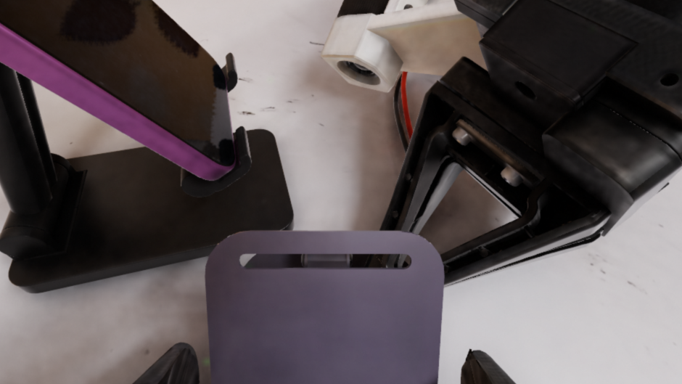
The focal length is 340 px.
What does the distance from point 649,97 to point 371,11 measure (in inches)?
4.56

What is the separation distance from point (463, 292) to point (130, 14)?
0.16 m

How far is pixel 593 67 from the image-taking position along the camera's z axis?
71 millimetres

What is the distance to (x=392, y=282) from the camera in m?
0.08

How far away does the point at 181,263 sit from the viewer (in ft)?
0.49

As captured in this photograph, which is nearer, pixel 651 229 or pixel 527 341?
pixel 527 341

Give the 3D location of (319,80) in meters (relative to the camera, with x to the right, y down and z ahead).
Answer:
(-0.015, -0.078, 0.241)

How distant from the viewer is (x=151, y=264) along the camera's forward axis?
14.2 centimetres

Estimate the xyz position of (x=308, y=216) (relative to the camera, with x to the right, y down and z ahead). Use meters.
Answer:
(-0.016, 0.012, 0.167)

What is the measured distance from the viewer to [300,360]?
0.09m

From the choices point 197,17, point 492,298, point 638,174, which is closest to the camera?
point 638,174

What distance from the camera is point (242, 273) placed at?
0.271 feet

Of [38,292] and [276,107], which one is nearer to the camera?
[38,292]

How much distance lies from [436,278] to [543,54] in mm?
56

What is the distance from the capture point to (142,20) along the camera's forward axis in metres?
0.11

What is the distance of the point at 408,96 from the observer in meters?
0.23

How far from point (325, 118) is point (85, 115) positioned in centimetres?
14.8

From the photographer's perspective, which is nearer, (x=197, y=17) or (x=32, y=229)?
(x=32, y=229)

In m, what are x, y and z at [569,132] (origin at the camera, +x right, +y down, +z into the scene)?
(0.048, -0.013, 0.073)

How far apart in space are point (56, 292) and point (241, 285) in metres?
0.11

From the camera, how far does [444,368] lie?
0.413 ft

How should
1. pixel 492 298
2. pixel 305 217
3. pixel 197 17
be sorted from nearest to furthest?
pixel 492 298 → pixel 305 217 → pixel 197 17

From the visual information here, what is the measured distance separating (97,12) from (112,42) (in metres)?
0.01
